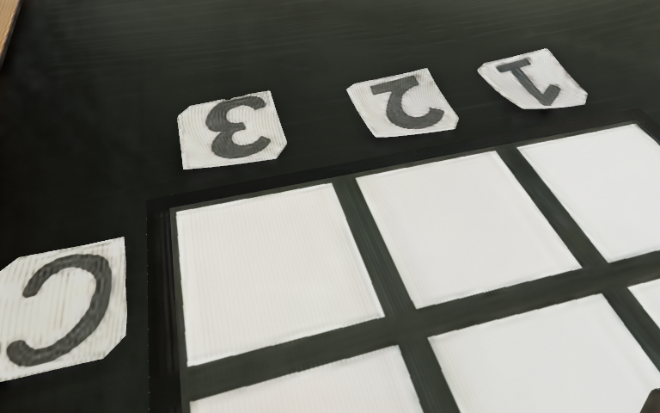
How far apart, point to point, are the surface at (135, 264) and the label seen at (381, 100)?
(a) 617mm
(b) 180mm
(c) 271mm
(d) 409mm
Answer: b
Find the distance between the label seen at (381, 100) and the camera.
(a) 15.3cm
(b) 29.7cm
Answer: b
